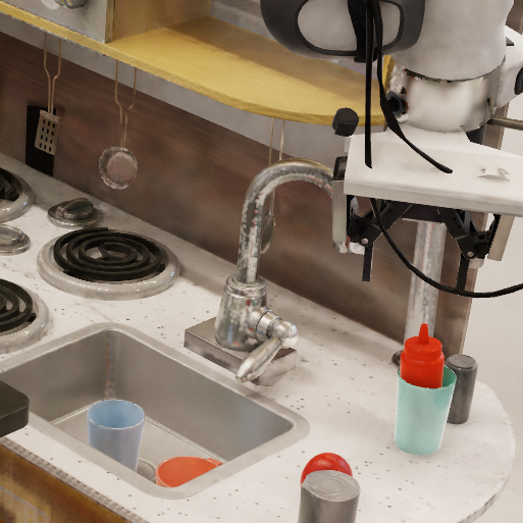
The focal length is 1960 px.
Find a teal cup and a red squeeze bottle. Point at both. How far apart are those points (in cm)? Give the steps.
Teal cup: at (414, 409), depth ~ 158.3 cm
Red squeeze bottle: at (416, 365), depth ~ 156.9 cm
Gap across the image ~ 3.5 cm
Depth gap = 158.3 - 156.9 = 1.4 cm
Distance = sqrt(gap across the image**2 + depth gap**2) = sqrt(3.5**2 + 1.4**2) = 3.8 cm
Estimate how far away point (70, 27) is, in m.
1.700
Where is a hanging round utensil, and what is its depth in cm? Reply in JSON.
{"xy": [115, 174], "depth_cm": 187.4}
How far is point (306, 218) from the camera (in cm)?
180.6
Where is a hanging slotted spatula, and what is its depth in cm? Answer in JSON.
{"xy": [57, 120], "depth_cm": 190.8}
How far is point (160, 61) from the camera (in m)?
1.652
